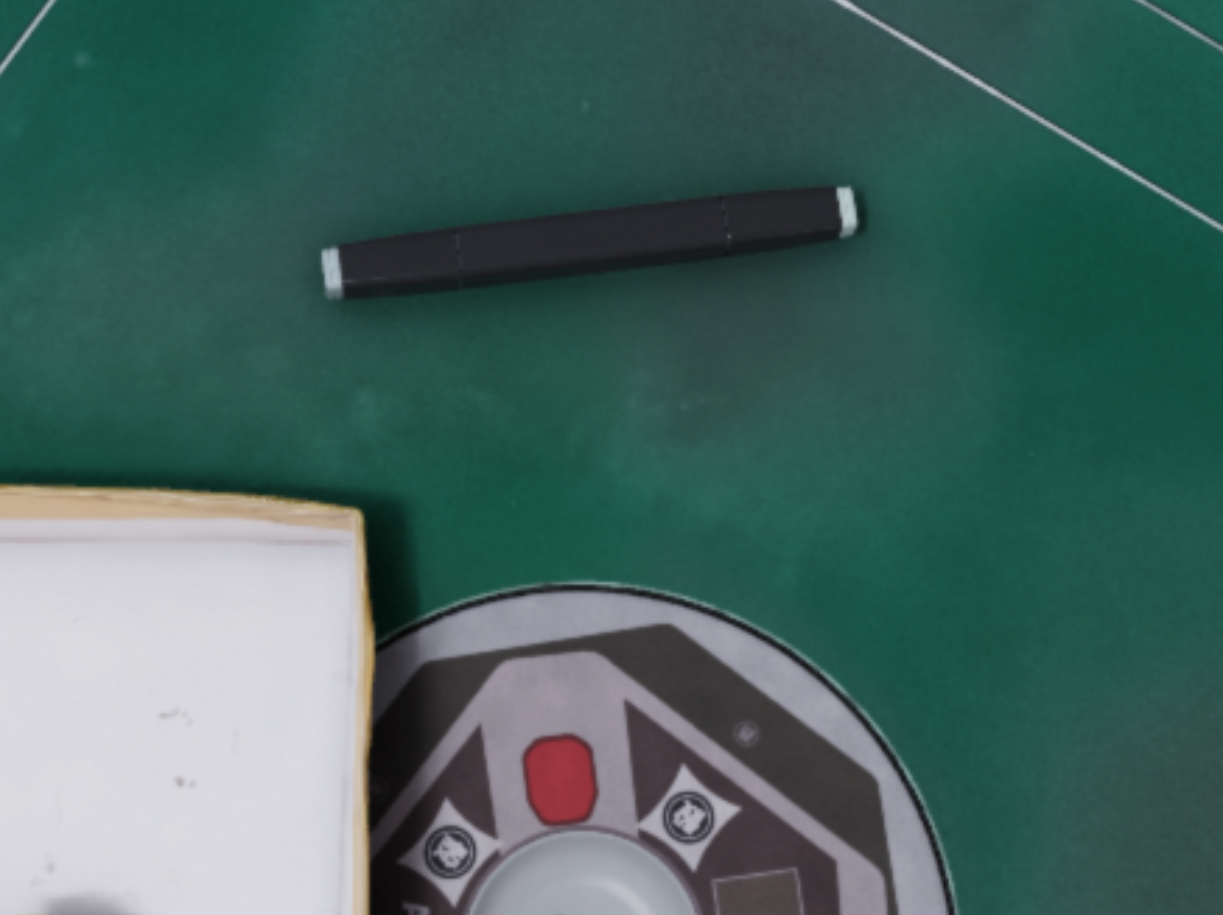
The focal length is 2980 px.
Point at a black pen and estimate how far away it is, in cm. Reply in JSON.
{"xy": [510, 250], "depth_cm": 82.0}
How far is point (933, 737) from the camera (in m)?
0.81
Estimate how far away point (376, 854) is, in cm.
78.7
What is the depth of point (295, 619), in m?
0.80
